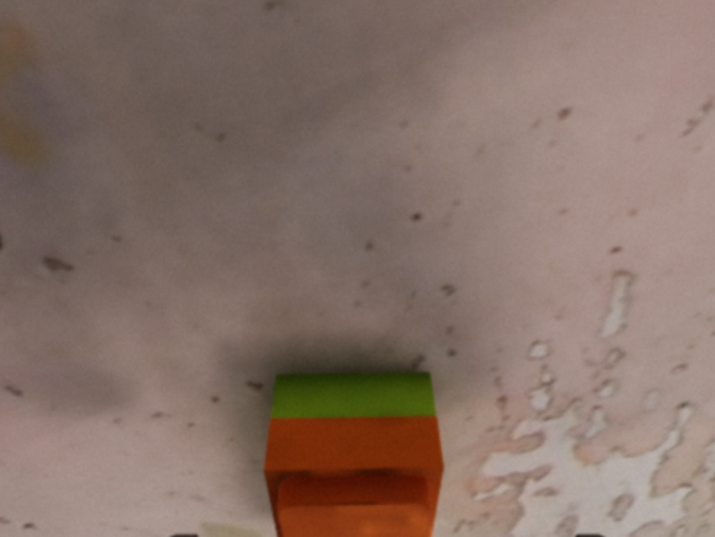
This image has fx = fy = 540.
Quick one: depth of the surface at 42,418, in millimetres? 116 millimetres.
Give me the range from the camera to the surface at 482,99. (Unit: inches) 2.8 inches.
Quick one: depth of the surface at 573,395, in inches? 4.5 inches.
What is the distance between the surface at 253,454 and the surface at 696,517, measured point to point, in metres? 0.120 metres.
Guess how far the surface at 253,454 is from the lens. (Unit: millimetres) 126 millimetres.
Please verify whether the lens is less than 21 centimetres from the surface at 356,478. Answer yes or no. Yes.
